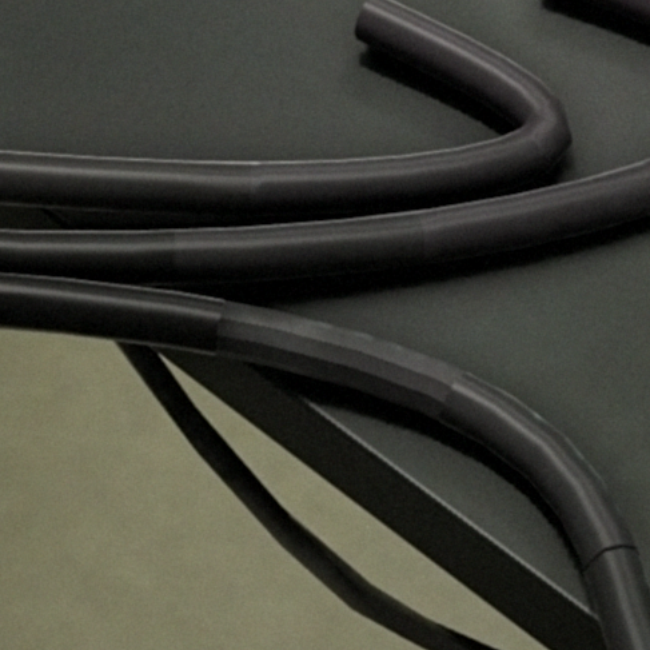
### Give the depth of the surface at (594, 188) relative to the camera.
45.0 centimetres

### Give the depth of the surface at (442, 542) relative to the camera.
42.7 centimetres

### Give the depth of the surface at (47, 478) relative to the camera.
174.4 centimetres

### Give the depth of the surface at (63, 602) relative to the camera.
168.7 centimetres

